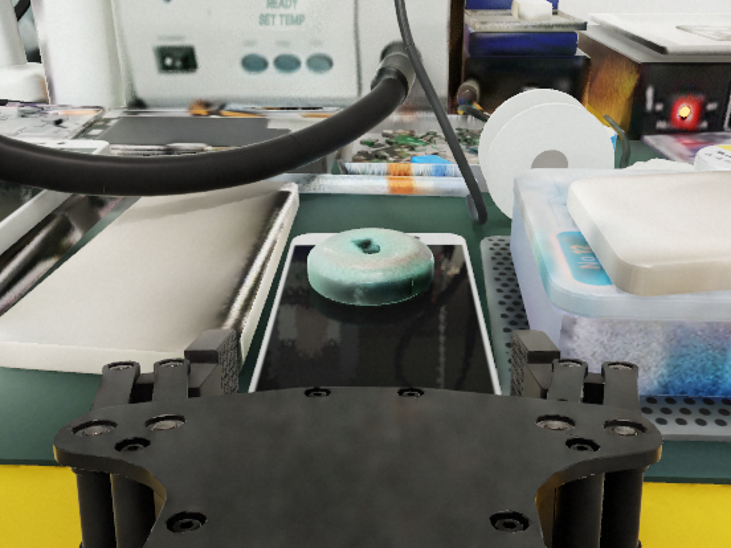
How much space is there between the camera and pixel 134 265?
0.805ft

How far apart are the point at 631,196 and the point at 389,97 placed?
0.186 meters

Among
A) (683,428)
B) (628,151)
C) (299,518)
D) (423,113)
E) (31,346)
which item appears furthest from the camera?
(423,113)

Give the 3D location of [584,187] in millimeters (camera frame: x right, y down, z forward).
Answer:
(70, -28, 215)

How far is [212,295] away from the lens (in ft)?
0.734

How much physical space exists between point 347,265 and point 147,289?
67 mm

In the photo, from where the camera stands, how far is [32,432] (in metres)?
0.182

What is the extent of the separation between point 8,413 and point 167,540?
13.8 cm

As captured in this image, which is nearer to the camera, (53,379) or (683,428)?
(683,428)

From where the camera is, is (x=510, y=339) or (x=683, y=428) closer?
(x=683, y=428)

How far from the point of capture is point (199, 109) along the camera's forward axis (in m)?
0.420

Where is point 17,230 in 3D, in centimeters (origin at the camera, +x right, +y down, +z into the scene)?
(-12.5, -1.5, 25.3)

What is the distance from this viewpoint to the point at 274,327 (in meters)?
0.209

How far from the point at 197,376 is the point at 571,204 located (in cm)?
12.9

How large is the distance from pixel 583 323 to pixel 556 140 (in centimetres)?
12.5

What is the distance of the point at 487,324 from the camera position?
0.224m

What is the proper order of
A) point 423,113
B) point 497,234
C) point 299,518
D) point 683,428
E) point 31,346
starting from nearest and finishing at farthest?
point 299,518 < point 683,428 < point 31,346 < point 497,234 < point 423,113

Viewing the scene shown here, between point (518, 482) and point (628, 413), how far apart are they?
0.031 m

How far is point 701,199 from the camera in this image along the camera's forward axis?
8.02 inches

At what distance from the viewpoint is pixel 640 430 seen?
10.2cm

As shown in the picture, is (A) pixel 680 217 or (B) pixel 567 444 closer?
(B) pixel 567 444

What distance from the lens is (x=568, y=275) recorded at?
0.590 ft

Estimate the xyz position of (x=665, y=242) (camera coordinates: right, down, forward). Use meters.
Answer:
(0.079, -0.008, 0.176)
